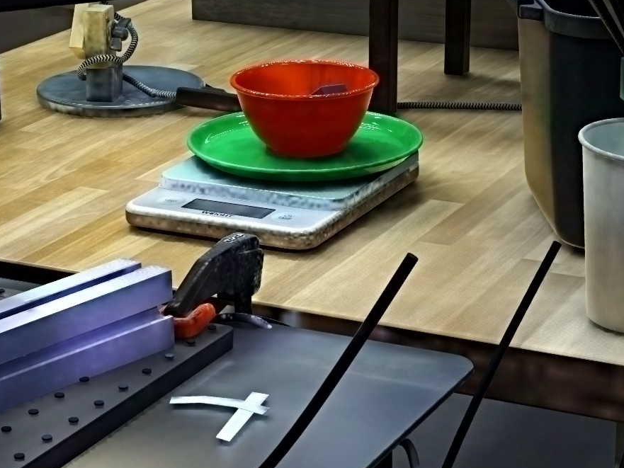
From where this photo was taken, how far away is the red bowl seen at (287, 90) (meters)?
Depth: 1.48 m.
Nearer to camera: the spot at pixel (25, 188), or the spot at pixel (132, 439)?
The spot at pixel (132, 439) is closer.
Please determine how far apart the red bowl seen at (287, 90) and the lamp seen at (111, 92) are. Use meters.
It comes to 0.24 m.
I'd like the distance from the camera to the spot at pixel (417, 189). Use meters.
That's 1.46 m.
